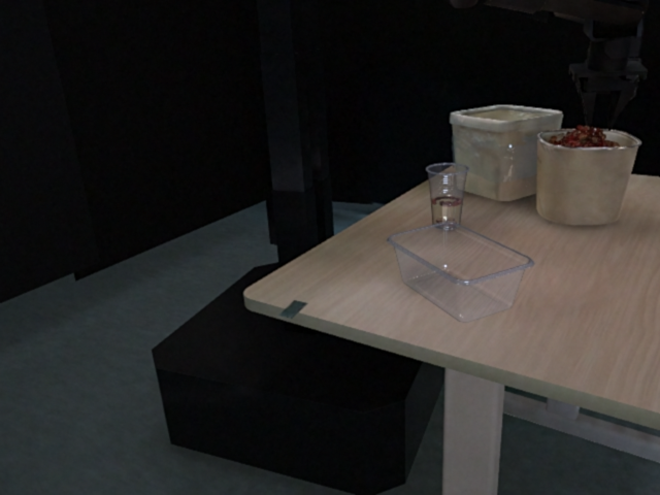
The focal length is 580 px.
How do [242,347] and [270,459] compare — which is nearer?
[270,459]

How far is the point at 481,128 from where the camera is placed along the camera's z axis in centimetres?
104.1

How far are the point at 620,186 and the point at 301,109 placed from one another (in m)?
0.608

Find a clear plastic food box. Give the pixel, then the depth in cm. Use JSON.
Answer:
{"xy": [434, 271], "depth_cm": 67.2}

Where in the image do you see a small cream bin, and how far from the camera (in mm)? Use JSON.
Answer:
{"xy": [560, 198], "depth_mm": 921}

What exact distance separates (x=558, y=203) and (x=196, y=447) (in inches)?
36.67

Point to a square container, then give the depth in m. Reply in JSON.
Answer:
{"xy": [507, 164], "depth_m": 1.024}

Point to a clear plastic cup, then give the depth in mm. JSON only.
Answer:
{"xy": [453, 175], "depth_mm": 900}

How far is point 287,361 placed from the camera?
1256mm

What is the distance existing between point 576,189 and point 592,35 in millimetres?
229

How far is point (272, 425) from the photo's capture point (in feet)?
3.888

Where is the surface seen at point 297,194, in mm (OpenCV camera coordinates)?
(-69, -113, 1228)

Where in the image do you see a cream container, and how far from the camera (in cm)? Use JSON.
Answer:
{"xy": [615, 136], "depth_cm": 97.3}

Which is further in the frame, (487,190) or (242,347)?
(242,347)

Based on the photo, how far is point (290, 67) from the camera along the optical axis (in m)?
1.131

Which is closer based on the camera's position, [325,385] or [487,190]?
[487,190]

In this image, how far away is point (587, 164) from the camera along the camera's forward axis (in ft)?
2.898

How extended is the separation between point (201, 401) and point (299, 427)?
234mm

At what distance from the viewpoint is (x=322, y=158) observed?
1.292 meters

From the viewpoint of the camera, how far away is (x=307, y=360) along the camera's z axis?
4.117 ft

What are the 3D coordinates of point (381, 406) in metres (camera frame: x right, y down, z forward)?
(0.097, 0.303, 1.094)

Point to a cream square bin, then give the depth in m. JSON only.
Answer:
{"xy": [471, 132], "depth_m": 1.067}

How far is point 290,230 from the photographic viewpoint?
4.163 feet
